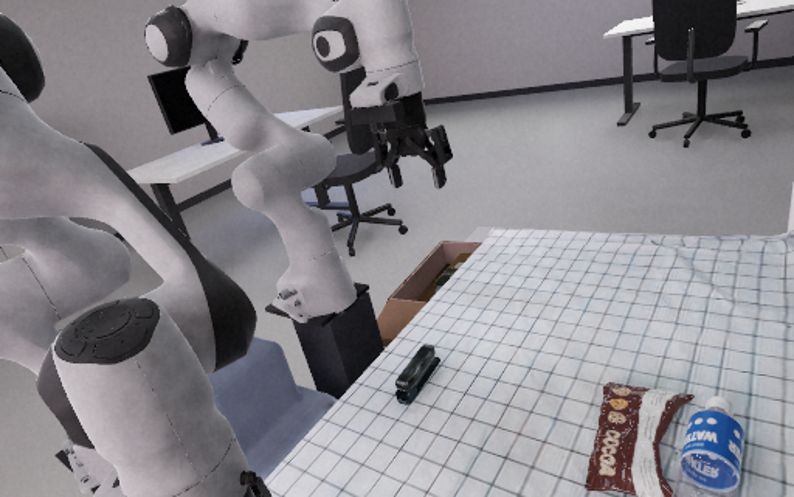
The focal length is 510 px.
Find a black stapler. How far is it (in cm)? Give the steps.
Pixel: (419, 367)
Edge pixels: (397, 400), (435, 349)
Span in pixels = sqrt((435 - 397)^2 + (400 - 349)^2) = 64 px
True span: about 11.3 cm
Depth = focal length * true span / span in pixels = 510 * 11.3 / 64 = 90.0 cm
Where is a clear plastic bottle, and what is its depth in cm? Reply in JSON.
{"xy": [707, 449], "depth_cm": 59.1}
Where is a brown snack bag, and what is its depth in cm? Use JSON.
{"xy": [624, 426], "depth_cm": 69.7}
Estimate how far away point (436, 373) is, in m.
0.907
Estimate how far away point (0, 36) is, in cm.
54.0
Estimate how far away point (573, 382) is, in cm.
81.5
